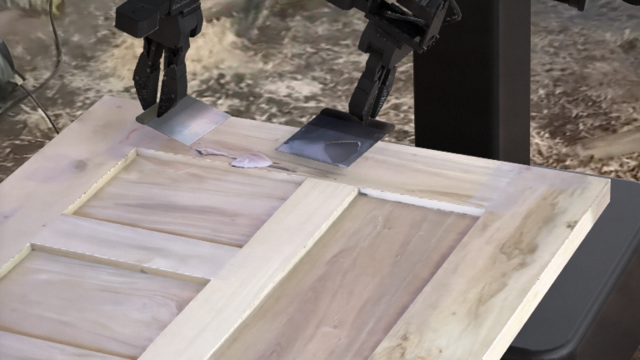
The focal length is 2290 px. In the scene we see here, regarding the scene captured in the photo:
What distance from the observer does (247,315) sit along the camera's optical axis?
114.06 inches

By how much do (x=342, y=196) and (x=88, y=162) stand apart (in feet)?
1.26

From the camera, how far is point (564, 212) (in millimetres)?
3095

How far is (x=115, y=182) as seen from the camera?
324.9 cm

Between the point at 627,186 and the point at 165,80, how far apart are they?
1.08m

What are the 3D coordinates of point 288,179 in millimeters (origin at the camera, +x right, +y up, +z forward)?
(-44, 1, 3228)

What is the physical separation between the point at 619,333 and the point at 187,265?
3.500 feet

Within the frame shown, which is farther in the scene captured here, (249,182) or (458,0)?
(458,0)

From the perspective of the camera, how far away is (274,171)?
323.4 cm

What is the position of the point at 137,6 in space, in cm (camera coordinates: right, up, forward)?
(-24.8, 23.7, 312.4)

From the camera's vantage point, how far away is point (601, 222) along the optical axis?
390.5 centimetres

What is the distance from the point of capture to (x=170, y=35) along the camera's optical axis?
10.510 ft

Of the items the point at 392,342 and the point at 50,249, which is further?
the point at 50,249

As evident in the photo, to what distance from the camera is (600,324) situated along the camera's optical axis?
12.115 feet

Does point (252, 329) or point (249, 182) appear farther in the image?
point (249, 182)

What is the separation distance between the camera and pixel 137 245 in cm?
305.9

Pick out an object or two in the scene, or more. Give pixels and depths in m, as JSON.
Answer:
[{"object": "metal scraper", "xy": [187, 113], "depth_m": 3.323}, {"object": "dark rectangular scraper", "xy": [331, 129], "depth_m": 3.305}]
